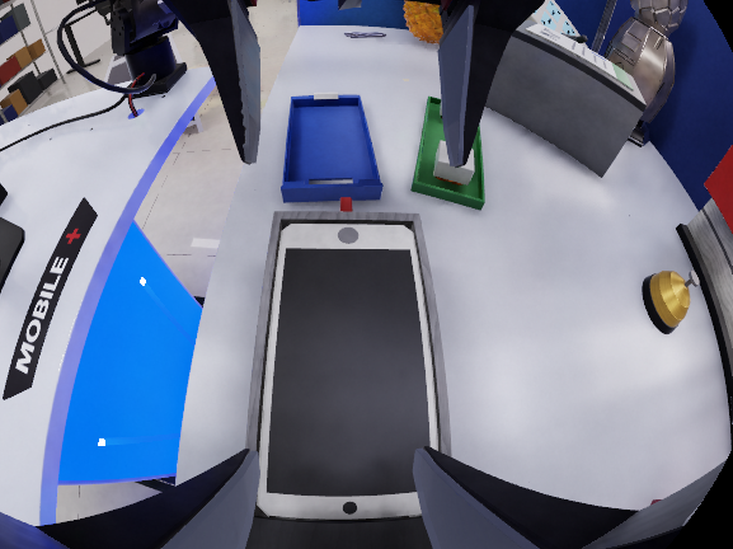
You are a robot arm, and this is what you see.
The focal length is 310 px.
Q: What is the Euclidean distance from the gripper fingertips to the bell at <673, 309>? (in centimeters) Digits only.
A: 25.9
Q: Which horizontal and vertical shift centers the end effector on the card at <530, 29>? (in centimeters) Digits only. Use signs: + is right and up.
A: (19.4, 27.8)
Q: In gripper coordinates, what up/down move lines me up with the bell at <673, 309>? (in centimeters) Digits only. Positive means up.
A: 1.8
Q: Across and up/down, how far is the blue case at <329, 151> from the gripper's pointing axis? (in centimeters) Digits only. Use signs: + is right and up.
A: (-0.1, 14.0)
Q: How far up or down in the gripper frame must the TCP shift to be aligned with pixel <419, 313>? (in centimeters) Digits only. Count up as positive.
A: 3.7
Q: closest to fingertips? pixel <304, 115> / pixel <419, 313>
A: pixel <419, 313>
